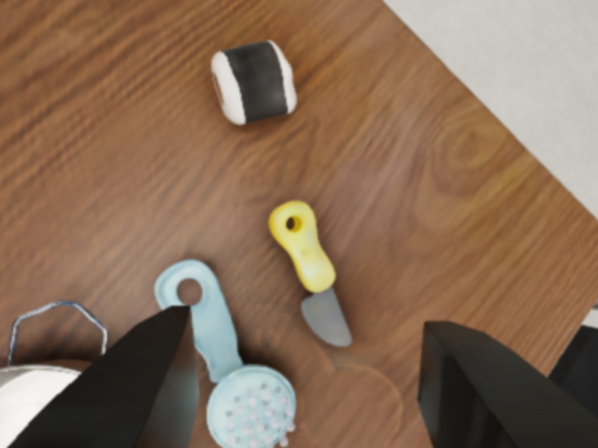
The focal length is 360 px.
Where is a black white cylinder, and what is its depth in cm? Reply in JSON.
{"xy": [254, 89], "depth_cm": 16.3}
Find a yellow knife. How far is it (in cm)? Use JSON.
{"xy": [318, 315], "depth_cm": 18.3}
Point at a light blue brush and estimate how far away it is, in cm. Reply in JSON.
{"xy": [233, 412], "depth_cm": 16.5}
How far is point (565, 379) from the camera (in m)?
0.398
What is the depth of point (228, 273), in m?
0.185
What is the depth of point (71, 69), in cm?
17.8
